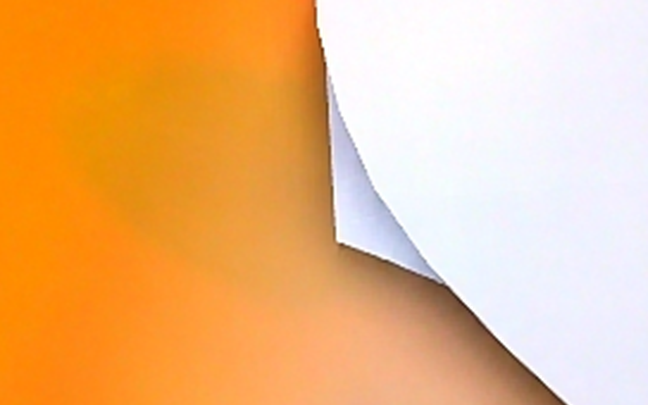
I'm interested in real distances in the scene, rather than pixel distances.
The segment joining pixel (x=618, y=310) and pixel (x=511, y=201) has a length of 14 millimeters.
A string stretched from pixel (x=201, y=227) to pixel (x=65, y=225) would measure 13 millimeters.
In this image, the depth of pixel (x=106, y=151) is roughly 176 millimeters.
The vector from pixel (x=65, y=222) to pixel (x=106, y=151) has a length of 8 millimeters.
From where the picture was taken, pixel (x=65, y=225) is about 174 millimeters away.
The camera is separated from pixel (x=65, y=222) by 174 millimeters.
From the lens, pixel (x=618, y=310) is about 160 millimeters away.
